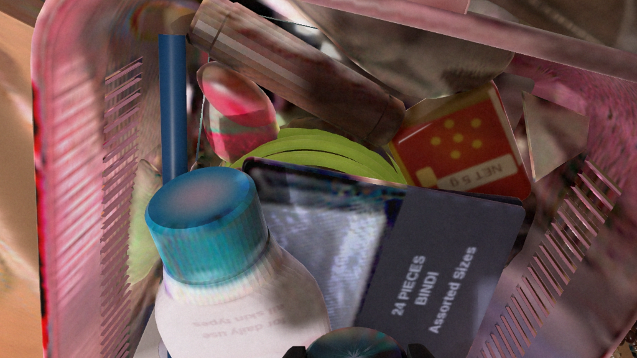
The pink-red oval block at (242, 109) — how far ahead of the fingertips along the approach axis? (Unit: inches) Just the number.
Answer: 2.7
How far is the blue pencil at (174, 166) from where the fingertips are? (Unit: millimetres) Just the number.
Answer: 76
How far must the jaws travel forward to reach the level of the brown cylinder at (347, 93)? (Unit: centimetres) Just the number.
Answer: 6.4
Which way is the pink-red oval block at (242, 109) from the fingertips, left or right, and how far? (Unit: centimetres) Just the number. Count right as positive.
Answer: -3.2
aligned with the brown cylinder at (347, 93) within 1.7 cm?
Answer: No.
